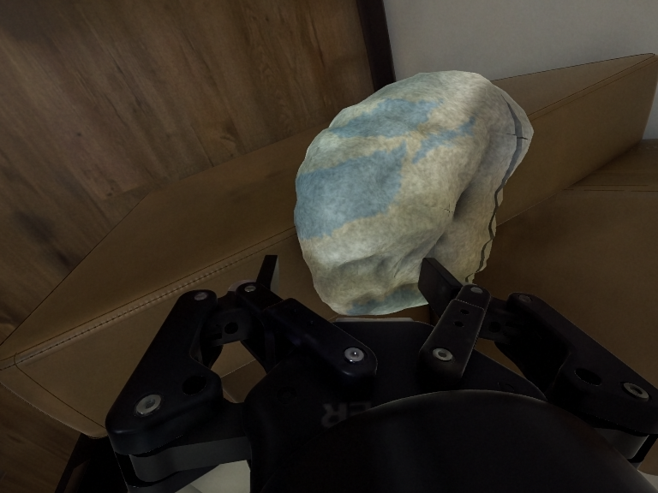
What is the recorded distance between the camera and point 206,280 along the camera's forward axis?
0.664ft

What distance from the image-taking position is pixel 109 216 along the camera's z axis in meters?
0.756

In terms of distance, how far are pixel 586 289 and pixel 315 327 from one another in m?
0.453

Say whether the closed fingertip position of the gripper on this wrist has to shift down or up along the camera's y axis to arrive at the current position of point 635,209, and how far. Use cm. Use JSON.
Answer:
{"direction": "up", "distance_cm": 5.0}

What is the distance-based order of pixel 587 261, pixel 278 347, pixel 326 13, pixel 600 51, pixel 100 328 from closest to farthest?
pixel 278 347 → pixel 100 328 → pixel 587 261 → pixel 600 51 → pixel 326 13

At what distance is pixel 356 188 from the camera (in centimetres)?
15.8

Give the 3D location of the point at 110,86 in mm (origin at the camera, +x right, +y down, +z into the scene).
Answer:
(-532, -388, 660)

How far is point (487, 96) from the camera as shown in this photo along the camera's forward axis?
172 millimetres

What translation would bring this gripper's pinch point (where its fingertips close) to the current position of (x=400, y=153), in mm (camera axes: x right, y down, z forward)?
(30, -64, -16)

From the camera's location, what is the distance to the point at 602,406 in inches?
2.85

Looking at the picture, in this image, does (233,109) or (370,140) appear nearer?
(370,140)

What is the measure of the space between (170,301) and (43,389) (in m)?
0.102

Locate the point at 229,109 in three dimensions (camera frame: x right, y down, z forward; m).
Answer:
(-0.283, -0.387, 0.769)

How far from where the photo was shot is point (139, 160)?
73.5 centimetres

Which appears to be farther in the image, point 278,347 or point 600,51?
point 600,51

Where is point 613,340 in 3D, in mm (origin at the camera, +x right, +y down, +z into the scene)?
(396, 130, 378)

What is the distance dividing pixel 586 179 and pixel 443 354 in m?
0.387

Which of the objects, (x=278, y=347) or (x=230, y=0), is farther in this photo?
(x=230, y=0)

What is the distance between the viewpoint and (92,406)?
20.5 cm

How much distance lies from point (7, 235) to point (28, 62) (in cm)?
42.1

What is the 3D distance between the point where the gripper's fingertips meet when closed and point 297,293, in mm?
76

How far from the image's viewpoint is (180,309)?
0.098m

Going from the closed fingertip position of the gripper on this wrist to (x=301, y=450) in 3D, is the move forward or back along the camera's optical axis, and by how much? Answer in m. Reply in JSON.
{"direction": "back", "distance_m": 0.131}

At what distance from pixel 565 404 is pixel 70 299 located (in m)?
0.324

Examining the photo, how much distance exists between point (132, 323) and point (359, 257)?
6.62 inches

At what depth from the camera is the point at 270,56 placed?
2.487 feet

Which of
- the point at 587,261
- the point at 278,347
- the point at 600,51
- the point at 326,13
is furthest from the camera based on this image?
the point at 326,13
